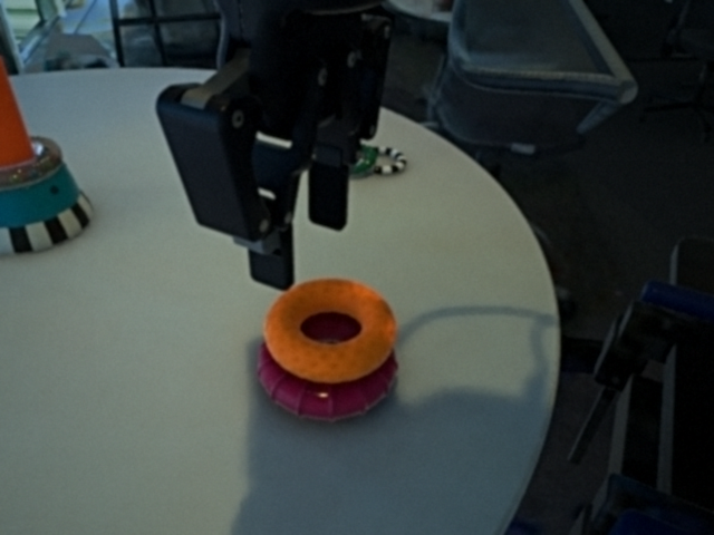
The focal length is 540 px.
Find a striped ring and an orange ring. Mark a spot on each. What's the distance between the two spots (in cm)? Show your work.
Striped ring: pixel (394, 167), depth ~ 61.1 cm
Orange ring: pixel (293, 350), depth ~ 33.6 cm
Gap across the image ~ 18.2 cm
Depth gap = 61.1 - 33.6 = 27.5 cm
Distance = sqrt(gap across the image**2 + depth gap**2) = sqrt(18.2**2 + 27.5**2) = 33.0 cm
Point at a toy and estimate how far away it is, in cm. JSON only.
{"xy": [8, 243], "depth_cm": 46.2}
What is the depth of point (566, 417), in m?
1.537
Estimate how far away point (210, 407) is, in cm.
35.2
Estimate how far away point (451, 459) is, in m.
0.329
